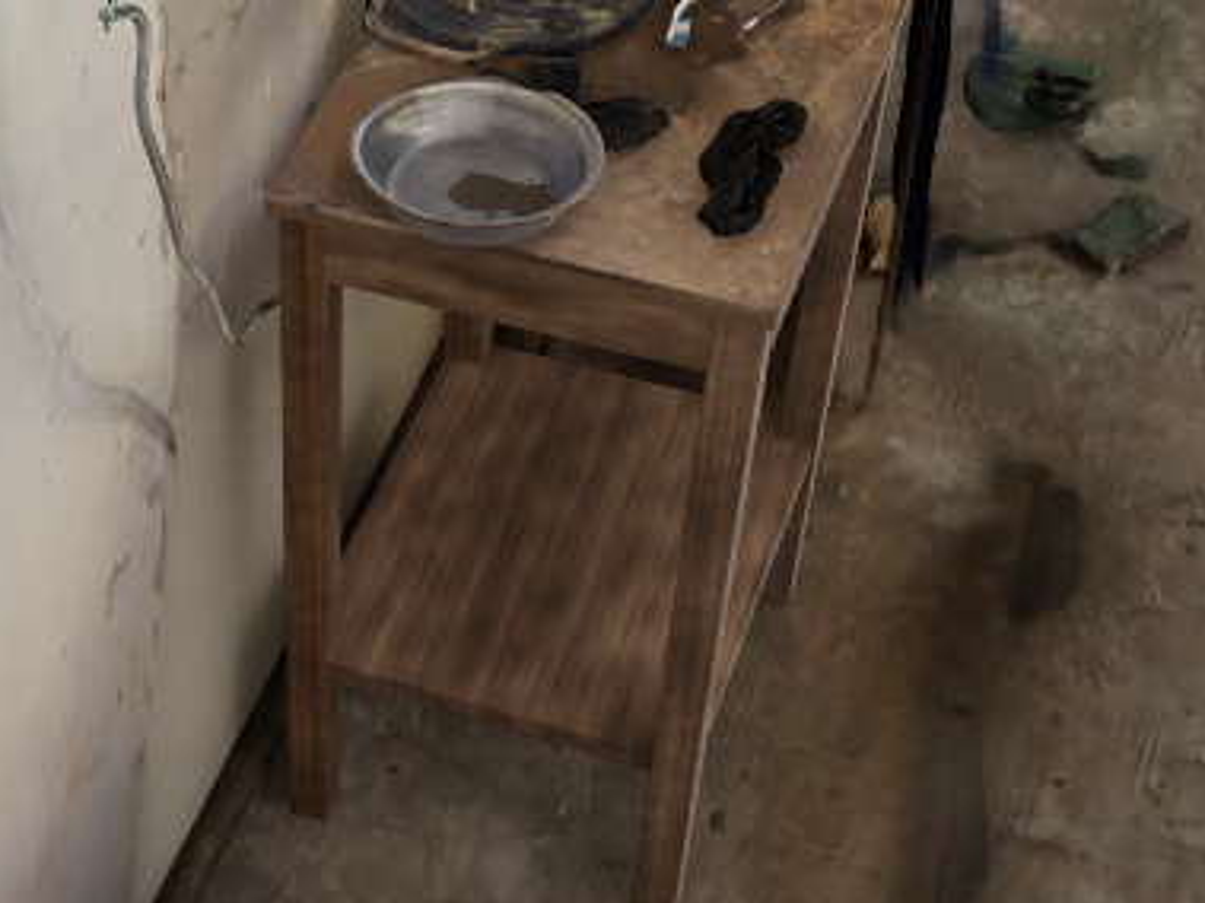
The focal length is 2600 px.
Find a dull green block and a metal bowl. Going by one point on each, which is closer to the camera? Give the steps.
Dull green block: pixel (1143, 217), depth ~ 307.3 cm
Metal bowl: pixel (516, 160), depth ~ 199.6 cm
Depths: 199.6 < 307.3
Closer: metal bowl
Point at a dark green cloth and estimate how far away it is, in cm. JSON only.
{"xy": [1019, 87], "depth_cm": 326.4}
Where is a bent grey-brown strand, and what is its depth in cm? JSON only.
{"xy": [147, 144], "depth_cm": 170.2}
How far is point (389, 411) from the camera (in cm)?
279.7
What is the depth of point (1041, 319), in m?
3.00
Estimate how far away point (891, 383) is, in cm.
293.1
